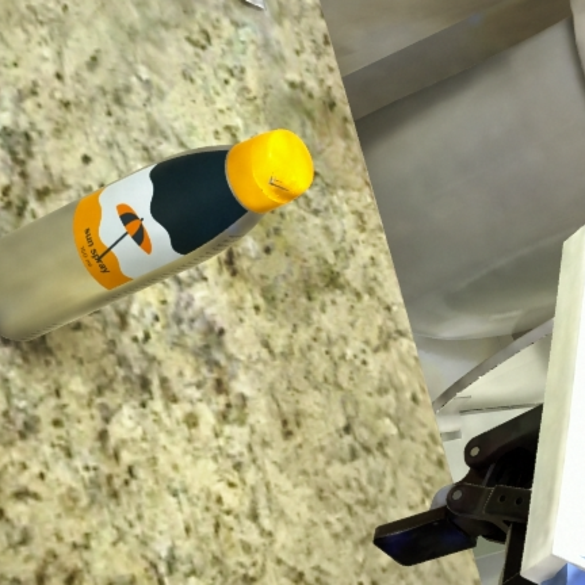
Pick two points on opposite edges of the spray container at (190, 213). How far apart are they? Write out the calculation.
Real size ≈ 5.2 cm
Edge pixels: (89, 193), (137, 292)
Size in pixels = √((137 − 89)² + (292 − 193)²) = 110 px
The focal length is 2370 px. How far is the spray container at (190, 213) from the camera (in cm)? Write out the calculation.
Distance from the camera = focal length × real size ÷ size in pixels = 2370 × 5.2 ÷ 110 = 112.0 cm
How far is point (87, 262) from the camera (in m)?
1.11
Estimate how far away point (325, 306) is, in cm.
137.7
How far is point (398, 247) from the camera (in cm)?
205.0
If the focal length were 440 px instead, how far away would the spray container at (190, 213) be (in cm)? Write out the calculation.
Distance from the camera = focal length × real size ÷ size in pixels = 440 × 5.2 ÷ 110 = 20.8 cm
